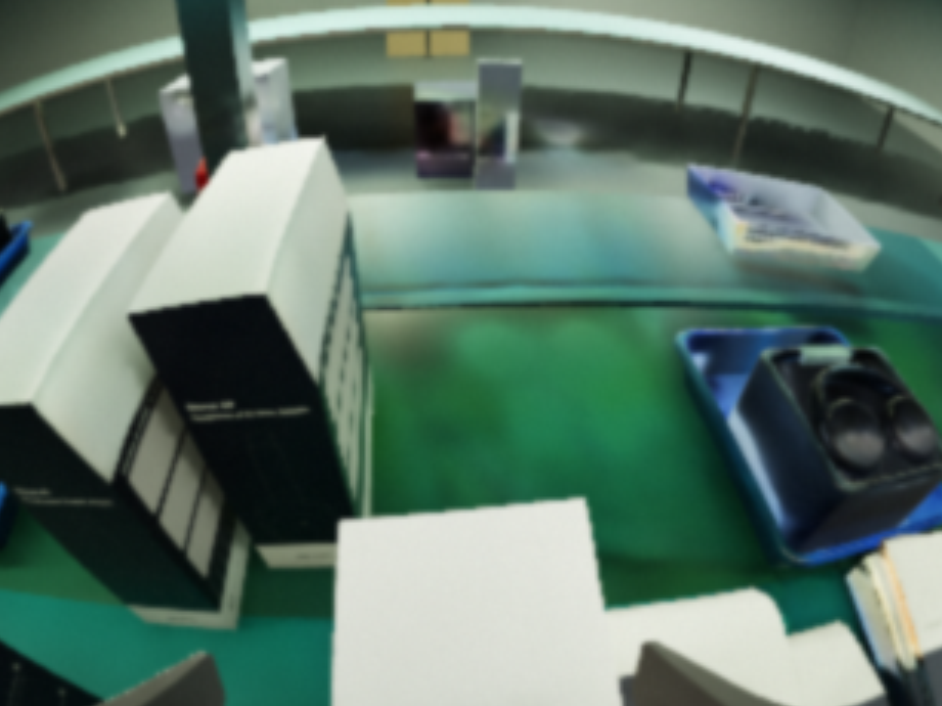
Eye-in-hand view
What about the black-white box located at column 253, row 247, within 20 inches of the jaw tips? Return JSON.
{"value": true}
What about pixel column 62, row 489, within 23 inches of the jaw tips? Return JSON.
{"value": true}
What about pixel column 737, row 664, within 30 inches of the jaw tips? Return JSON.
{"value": true}
